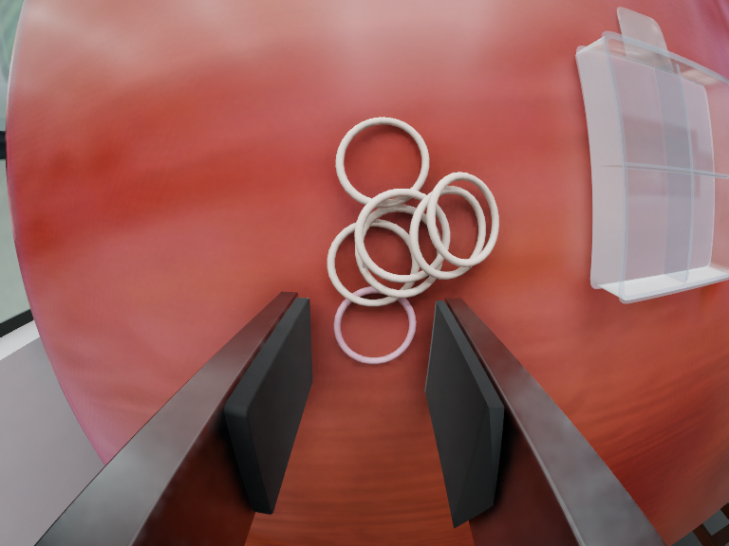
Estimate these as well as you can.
The sideways and vertical offset from the gripper's axis to point (x=78, y=413) is 13 cm left and 5 cm down.
Measured at the fingertips, my distance to point (x=277, y=112) is 6 cm.
To bring the jaws onto point (x=314, y=249) vertically in the wrist view, the gripper should travel 2 cm up.
The side of the gripper that point (x=314, y=249) is on is the left.
